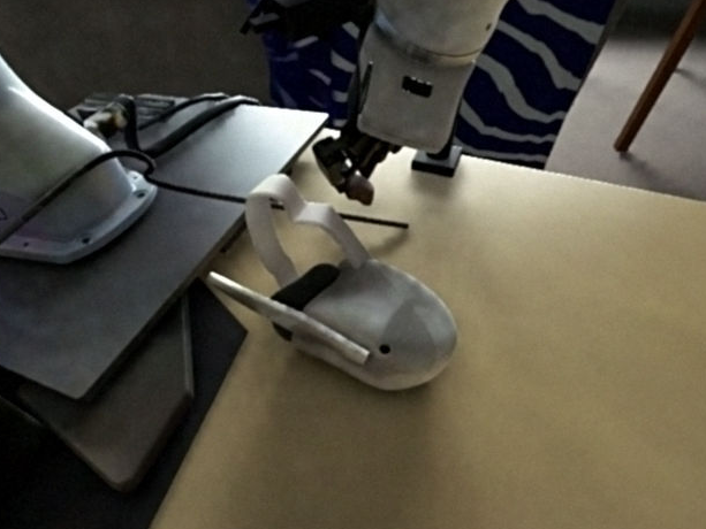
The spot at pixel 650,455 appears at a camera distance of 11.9 in.
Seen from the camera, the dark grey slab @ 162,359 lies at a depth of 13.0 in.
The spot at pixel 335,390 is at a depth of 13.2 in.
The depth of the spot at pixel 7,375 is 13.3 in.
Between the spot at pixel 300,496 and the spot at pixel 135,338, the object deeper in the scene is the spot at pixel 135,338.
